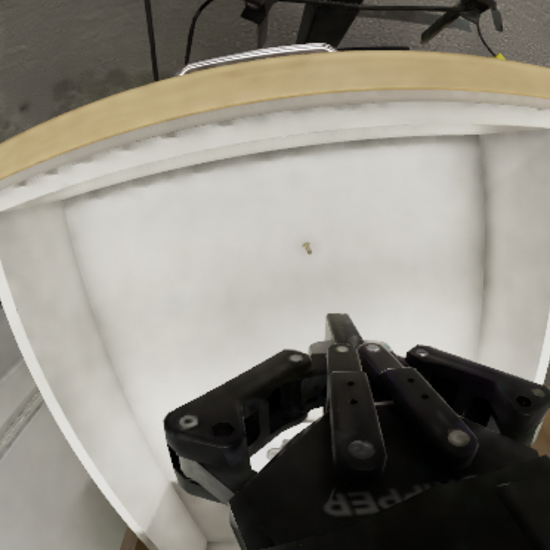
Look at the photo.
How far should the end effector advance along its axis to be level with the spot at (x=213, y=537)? Approx. 116 mm.
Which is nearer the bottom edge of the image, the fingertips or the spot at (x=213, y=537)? The spot at (x=213, y=537).
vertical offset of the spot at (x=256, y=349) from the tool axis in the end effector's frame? 70 mm down.
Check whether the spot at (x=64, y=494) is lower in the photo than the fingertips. Yes.
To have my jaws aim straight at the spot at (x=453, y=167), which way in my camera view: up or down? Up.
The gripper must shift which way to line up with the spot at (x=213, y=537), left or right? Left.
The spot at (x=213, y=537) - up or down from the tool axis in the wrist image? Down.
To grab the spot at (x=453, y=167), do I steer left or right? Right.
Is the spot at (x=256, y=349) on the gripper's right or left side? Left.
